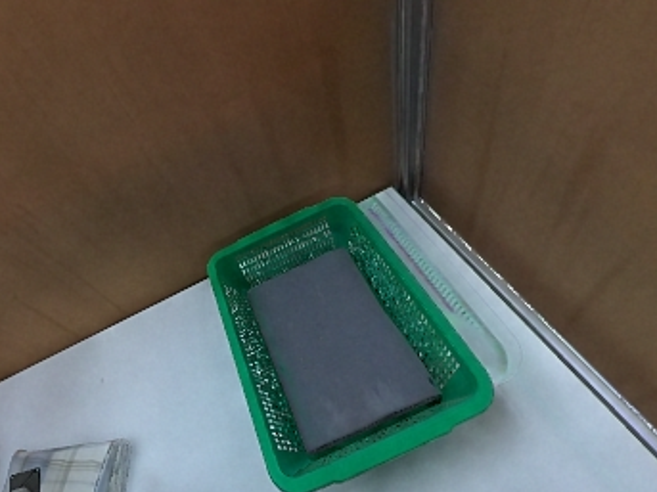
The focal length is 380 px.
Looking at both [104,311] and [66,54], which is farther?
[104,311]

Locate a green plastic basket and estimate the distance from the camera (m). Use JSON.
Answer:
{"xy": [311, 473], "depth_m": 0.442}

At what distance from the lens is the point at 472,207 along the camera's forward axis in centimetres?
67.5

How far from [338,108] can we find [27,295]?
57.8 centimetres

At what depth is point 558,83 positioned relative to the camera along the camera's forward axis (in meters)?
0.418

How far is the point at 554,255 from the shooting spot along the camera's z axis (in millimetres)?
570

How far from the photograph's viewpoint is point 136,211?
0.514 meters

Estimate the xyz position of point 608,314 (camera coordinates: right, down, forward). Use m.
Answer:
(0.302, 0.072, 0.549)

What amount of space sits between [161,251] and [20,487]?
0.359 m

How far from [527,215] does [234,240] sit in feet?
1.443

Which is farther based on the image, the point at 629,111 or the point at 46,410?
the point at 46,410

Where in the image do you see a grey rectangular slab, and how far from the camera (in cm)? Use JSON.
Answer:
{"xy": [349, 385], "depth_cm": 54.7}

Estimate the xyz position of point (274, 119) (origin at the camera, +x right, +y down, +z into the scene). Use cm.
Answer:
(-9.1, -18.7, 52.6)

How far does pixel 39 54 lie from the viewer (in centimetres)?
30.9

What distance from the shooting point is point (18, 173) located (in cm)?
37.9

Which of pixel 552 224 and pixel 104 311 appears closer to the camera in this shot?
pixel 552 224

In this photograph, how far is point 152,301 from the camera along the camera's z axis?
68.4 cm

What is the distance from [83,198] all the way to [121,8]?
10.06 inches

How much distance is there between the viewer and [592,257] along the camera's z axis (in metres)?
0.516
